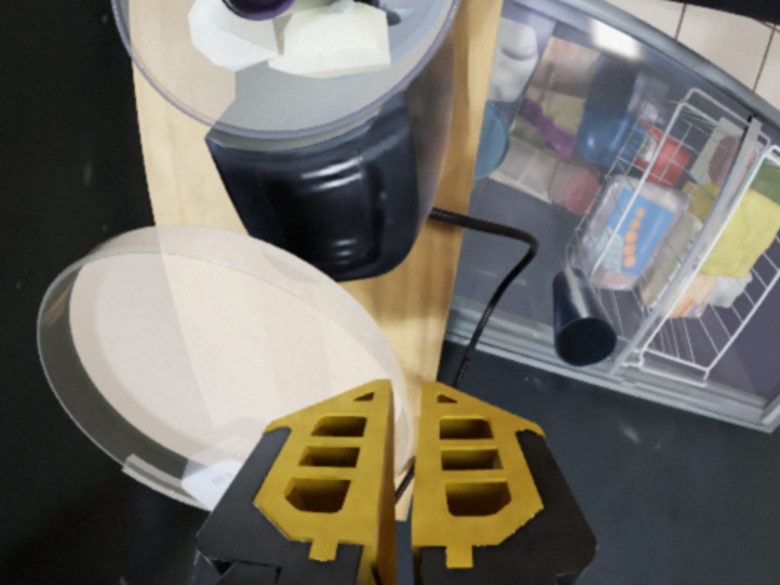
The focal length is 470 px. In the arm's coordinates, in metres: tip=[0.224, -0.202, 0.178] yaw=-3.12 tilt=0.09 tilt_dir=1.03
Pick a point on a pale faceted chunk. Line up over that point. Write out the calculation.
Pale faceted chunk: pixel (310, 49)
Going straight down, the gripper lands at: (429, 181)
Gap right in the image ≈ -0.034 m
Gap up in the image ≈ 0.079 m
Image right, in the arm's axes = (cos(yaw), sin(yaw)) = (cos(-3.12), sin(-3.12)) = (-1.000, -0.022)
Image up, in the arm's axes = (-sin(yaw), cos(yaw)) = (0.022, -1.000)
Move = gap right × image right + gap up × image up = -0.034 × (-1.000, -0.022) + 0.079 × (0.022, -1.000) = (0.036, -0.078) m
Goal = tip + move = (0.224, -0.202) + (0.036, -0.078) = (0.260, -0.280) m
Distance to move = √(0.036² + (-0.078)²) = 0.086 m
Lined up to begin with (within 0.02 m)? 0.086 ≥ 0.02, so no
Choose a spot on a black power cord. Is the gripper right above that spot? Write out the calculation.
Black power cord: pixel (517, 233)
Going straight down, the gripper lands at: (429, 181)
Gap right in the image ≈ 0.050 m
Gap up in the image ≈ -0.035 m
Image right, in the arm's axes = (cos(yaw), sin(yaw)) = (cos(-3.12), sin(-3.12)) = (-1.000, -0.022)
Image up, in the arm's axes = (-sin(yaw), cos(yaw)) = (0.022, -1.000)
Move = gap right × image right + gap up × image up = 0.050 × (-1.000, -0.022) + (-0.035) × (0.022, -1.000) = (-0.051, 0.034) m
Goal = tip + move = (0.224, -0.202) + (-0.051, 0.034) = (0.173, -0.168) m
Distance to move = √((-0.051)² + 0.034²) = 0.061 m
Lined up (within 0.02 m)? 0.061 ≥ 0.02, so no
